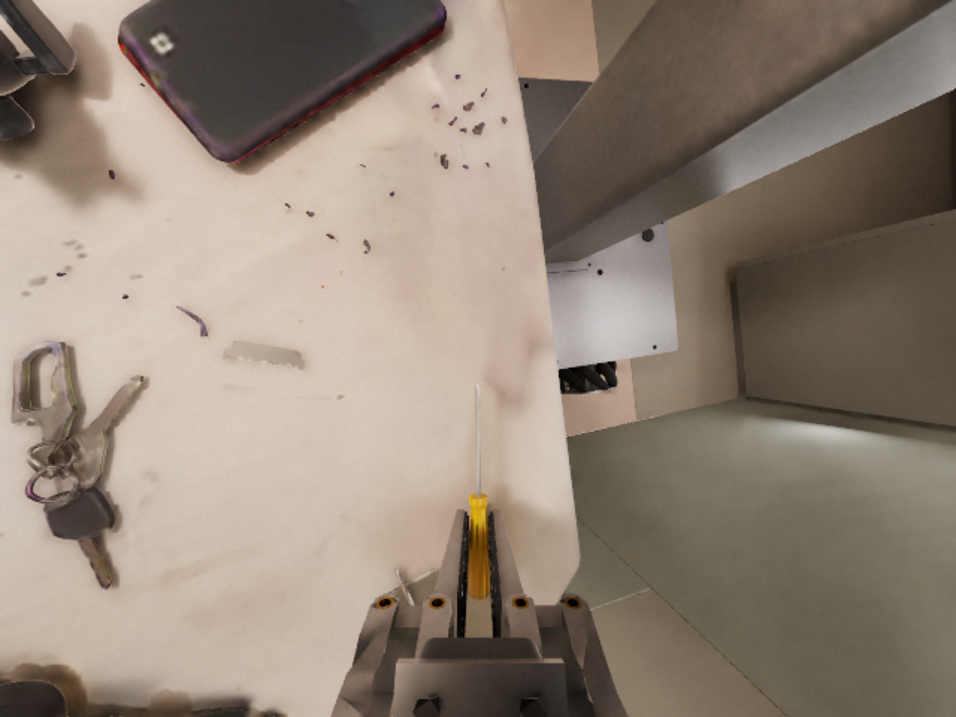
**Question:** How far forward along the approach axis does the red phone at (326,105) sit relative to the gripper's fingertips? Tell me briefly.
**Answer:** 0.006 m from the fingertips.

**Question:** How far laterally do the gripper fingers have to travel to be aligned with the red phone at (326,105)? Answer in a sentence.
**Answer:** It's 0.091 m left.

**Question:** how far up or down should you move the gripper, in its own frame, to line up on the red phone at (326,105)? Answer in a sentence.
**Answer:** Nudge it 0.251 m up.

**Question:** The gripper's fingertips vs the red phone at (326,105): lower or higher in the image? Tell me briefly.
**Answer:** The gripper's fingertips are lower in the image.

